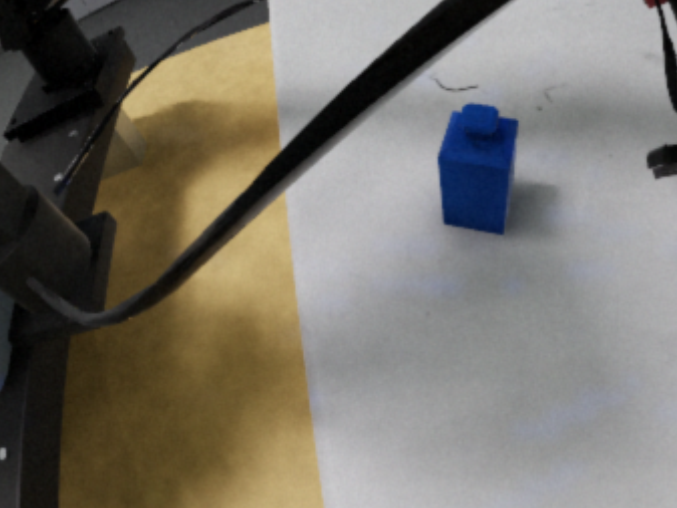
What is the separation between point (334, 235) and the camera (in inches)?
14.03

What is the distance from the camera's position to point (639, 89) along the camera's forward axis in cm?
37.1

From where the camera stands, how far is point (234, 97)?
532 millimetres

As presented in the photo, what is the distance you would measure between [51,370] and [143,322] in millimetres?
126

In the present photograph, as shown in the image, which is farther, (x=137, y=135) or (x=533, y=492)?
(x=137, y=135)

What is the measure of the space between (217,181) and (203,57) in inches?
10.30

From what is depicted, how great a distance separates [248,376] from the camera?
13.34 inches

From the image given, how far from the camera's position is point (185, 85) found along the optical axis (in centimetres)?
57.8

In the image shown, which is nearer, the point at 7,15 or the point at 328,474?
the point at 328,474

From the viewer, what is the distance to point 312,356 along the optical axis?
30.9 centimetres

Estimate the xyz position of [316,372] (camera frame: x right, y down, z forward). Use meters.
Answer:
(-0.014, 0.077, 0.302)

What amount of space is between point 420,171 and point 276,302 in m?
0.154

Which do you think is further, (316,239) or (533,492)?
(316,239)

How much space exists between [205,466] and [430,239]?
0.754 feet

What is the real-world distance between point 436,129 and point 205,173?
0.766 feet

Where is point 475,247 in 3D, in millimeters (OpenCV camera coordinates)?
(95, -5, 323)

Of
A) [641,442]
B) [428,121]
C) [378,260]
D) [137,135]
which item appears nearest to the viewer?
[641,442]

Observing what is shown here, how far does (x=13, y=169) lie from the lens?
376mm

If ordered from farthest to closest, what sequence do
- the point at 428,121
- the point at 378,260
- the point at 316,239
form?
the point at 428,121 > the point at 316,239 > the point at 378,260

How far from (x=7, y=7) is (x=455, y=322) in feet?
1.410

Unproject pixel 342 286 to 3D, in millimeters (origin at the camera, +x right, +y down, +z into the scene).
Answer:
(3, 22, 332)

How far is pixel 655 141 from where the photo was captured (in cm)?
33.6

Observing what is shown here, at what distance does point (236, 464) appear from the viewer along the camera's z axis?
0.304m
